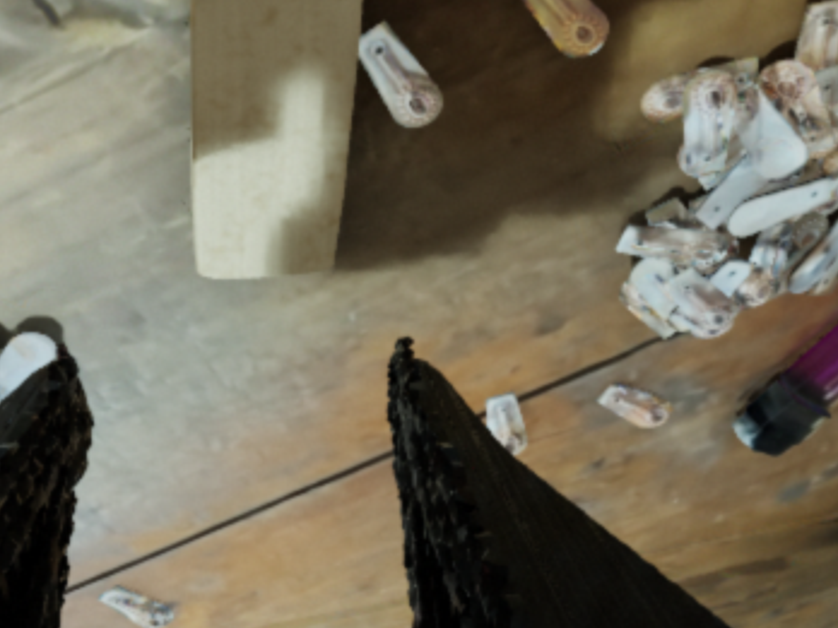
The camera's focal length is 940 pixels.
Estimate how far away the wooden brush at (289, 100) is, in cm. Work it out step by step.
Physical span ≈ 3.1 cm
Endpoints: (190, 94), (353, 105)
Apparent span = √((353 - 190)² + (105 - 94)²) = 163 px
Distance = focal length · physical span / apparent span = 940 · 3.1 / 163 = 17.9 cm
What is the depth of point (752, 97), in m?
0.219
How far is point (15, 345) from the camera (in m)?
0.229
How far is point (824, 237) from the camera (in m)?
0.247
